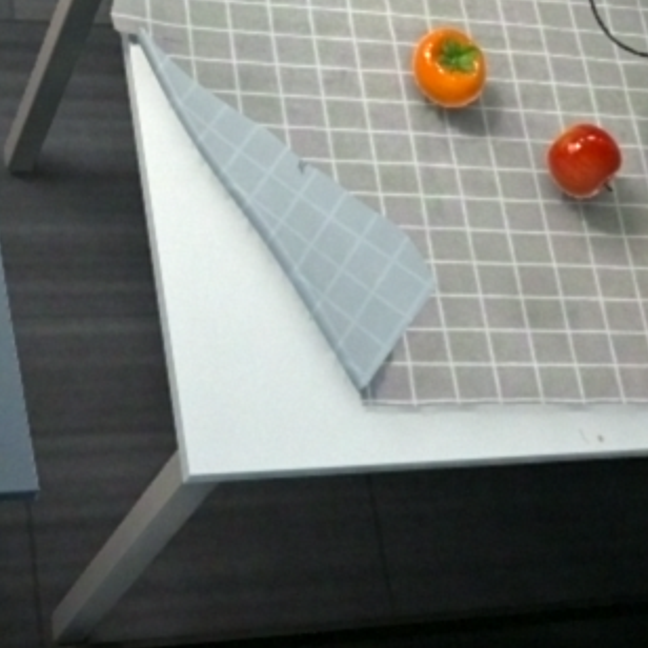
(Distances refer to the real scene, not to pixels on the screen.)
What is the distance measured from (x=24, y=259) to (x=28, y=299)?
0.208 ft

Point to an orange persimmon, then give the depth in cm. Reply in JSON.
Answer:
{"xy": [457, 66], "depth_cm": 188.1}

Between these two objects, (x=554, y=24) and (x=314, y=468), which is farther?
(x=554, y=24)

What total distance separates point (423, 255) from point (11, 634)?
0.831 meters

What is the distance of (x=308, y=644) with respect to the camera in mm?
2407

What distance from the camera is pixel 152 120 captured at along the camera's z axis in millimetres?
1784

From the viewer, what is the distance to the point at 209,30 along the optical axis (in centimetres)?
185.4

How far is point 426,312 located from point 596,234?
0.798ft

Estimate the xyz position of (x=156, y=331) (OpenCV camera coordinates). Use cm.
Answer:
(-24.3, 1.0, 253.3)

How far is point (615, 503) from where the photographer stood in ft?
8.781

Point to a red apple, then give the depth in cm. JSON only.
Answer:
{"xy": [577, 148], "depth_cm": 186.7}

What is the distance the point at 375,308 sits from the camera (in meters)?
1.776

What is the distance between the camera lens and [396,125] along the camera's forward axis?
1886 millimetres

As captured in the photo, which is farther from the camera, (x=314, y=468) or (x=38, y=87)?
(x=38, y=87)

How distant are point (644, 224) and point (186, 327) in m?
0.563

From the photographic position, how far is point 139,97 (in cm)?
179.1

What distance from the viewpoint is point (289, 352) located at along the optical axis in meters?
1.727

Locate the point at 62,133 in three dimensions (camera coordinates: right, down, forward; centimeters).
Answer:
(-39.5, -28.7, 261.4)

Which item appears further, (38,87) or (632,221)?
(38,87)
